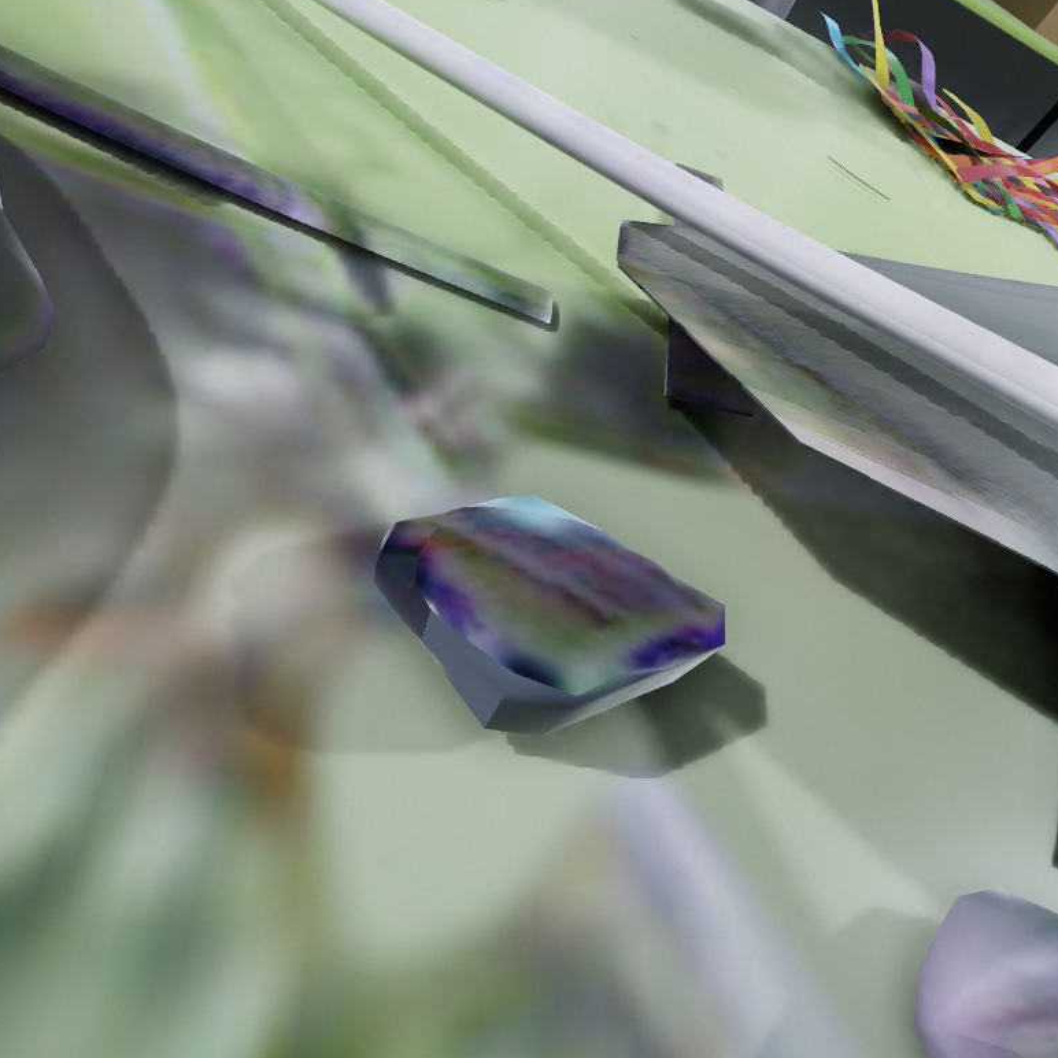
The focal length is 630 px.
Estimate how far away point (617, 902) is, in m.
0.07
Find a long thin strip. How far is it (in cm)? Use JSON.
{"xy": [81, 99], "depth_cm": 10.6}
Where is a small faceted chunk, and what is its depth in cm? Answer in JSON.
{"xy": [517, 637], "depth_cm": 6.5}
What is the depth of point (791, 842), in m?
0.08
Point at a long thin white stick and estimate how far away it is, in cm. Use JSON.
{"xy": [913, 318], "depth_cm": 9.4}
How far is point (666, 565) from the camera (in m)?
0.10
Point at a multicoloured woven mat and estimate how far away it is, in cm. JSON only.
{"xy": [969, 165], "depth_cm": 35.4}
